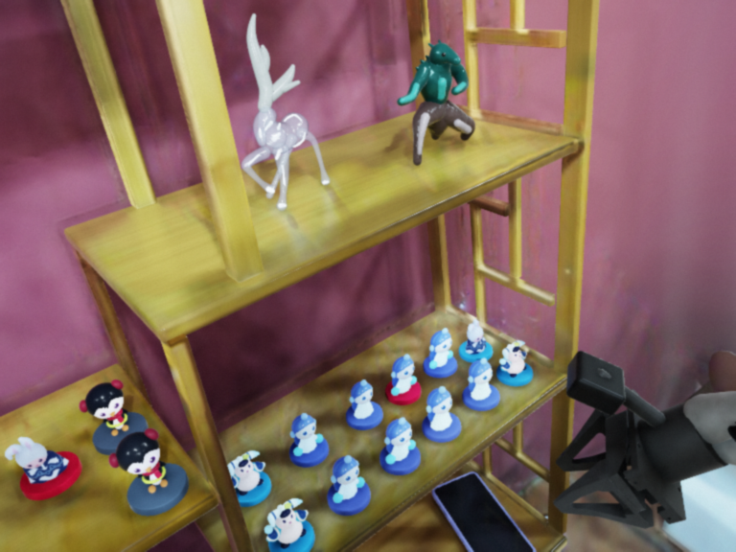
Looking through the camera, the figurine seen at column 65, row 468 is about 48.5 cm away.
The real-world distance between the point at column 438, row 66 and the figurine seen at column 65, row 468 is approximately 47.8 cm.
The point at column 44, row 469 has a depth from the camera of 47.2 cm.
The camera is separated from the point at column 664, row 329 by 141.3 cm.
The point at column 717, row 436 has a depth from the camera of 46.6 cm.
